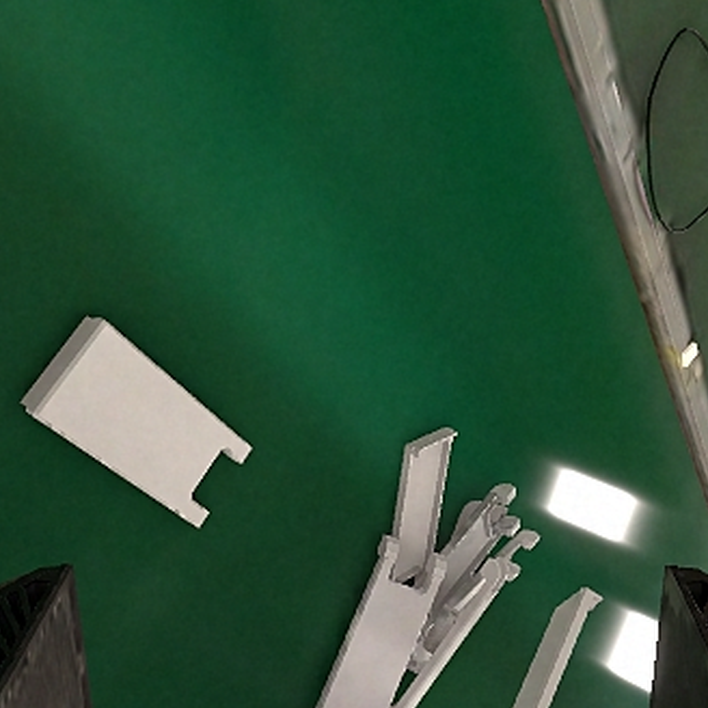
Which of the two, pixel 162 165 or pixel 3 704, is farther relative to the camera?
pixel 162 165

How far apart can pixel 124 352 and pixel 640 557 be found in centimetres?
68.7

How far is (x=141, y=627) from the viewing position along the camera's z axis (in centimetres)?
40.0

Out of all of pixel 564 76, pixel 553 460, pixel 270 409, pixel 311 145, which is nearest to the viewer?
pixel 311 145

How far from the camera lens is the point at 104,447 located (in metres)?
0.34

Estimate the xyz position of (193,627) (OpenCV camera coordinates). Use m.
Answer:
(-0.068, 0.117, 0.425)

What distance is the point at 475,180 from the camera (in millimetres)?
484

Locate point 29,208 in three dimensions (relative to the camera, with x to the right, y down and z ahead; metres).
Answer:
(-0.100, -0.045, 0.299)

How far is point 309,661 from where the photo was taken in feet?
1.66

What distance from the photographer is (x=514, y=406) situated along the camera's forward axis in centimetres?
59.8

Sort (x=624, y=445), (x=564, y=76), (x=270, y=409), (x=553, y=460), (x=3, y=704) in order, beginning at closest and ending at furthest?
(x=3, y=704), (x=270, y=409), (x=564, y=76), (x=553, y=460), (x=624, y=445)

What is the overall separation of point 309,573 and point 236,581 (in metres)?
0.05

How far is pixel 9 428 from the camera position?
0.32 meters

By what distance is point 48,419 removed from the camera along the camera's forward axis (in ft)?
1.04

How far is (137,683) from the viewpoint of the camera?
0.41m

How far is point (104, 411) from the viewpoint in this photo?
1.092 ft

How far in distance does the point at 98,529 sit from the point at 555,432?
0.38 m

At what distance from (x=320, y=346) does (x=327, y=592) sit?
5.57 inches

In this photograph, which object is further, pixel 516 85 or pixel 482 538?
pixel 482 538

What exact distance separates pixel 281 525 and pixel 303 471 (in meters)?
0.03

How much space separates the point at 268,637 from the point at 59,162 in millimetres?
264

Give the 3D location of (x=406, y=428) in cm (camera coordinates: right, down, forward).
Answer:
(2.8, 3.9, 50.8)

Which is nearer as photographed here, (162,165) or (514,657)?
(162,165)
